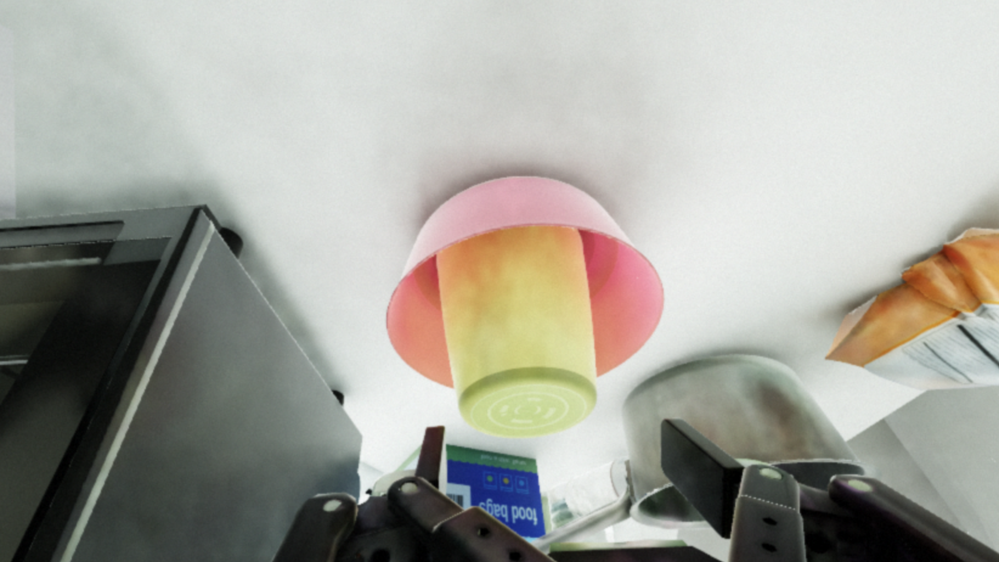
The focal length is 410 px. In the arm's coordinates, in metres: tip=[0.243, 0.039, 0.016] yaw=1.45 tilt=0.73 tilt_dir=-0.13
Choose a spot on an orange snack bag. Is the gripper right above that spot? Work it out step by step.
Orange snack bag: pixel (963, 299)
Spot straight below the gripper: (545, 425)
Error right in the picture ~ 0.225 m
Error up in the picture ~ 0.002 m
Picture right, in the arm's axes = (cos(yaw), sin(yaw)) = (cos(1.45), sin(1.45)) = (0.121, 0.993)
Picture up, in the arm's axes = (-sin(yaw), cos(yaw)) = (-0.993, 0.121)
Move = error right * picture right + error up * picture up = 0.225 * (0.121, 0.993) + 0.002 * (-0.993, 0.121) = (0.025, 0.224) m
Target = tip + move = (0.243, 0.039) + (0.025, 0.224) = (0.268, 0.263) m
Length of the move = sqrt(0.025**2 + 0.224**2) = 0.225 m
Lined up (within 0.02 m)? 0.225 >= 0.02, so no
